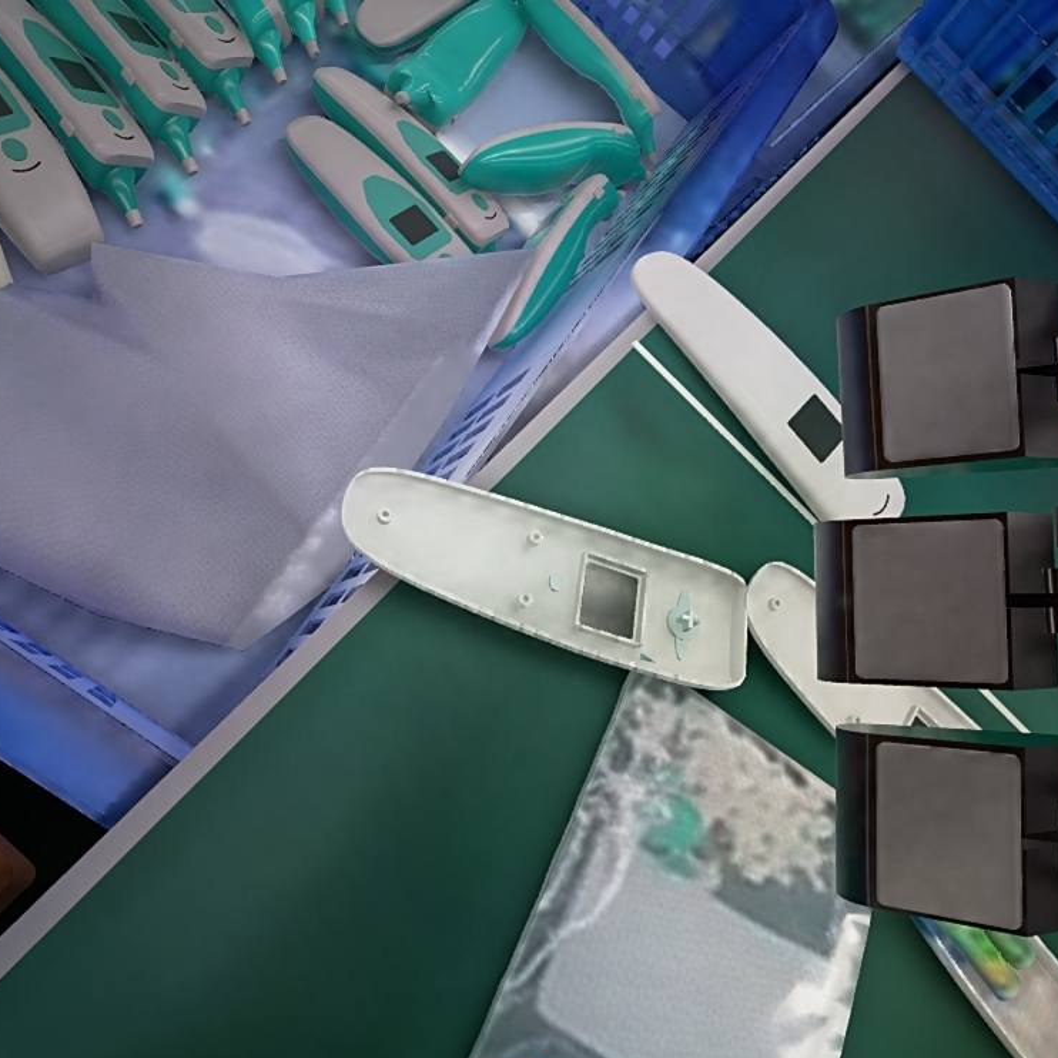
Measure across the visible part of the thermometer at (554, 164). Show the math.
Real span ≈ 3.7 cm
Endpoints: (550, 124), (557, 189)
Apparent span = √((557 − 550)² + (189 − 124)²) = 65 px
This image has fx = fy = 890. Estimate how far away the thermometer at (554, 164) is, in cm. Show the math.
Depth = focal length × real span / apparent span = 890 × 3.7 / 65 = 50.7 cm
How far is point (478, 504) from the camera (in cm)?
26.4
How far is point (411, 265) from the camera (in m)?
0.461
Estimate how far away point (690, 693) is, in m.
0.271
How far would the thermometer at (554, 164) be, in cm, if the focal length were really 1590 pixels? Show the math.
Depth = focal length × real span / apparent span = 1590 × 3.7 / 65 = 90.5 cm
